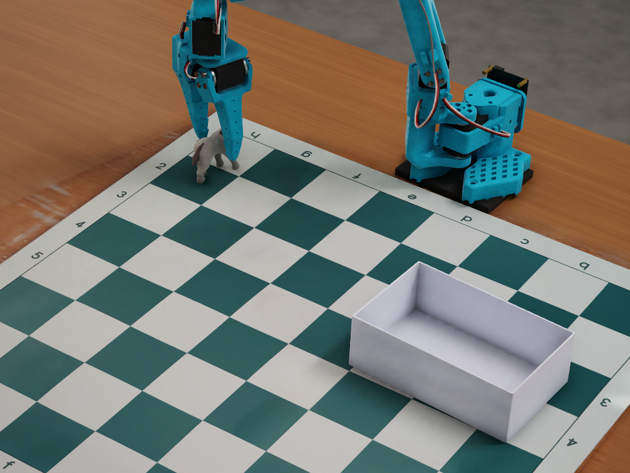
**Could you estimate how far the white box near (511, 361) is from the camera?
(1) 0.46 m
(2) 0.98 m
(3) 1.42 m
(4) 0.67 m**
3

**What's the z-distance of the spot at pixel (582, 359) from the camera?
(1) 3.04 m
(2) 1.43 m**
2

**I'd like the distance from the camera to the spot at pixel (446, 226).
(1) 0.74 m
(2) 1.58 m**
2

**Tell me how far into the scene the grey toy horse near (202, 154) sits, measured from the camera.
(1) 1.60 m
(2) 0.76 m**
1

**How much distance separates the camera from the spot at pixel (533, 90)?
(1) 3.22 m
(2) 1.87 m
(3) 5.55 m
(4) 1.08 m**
1

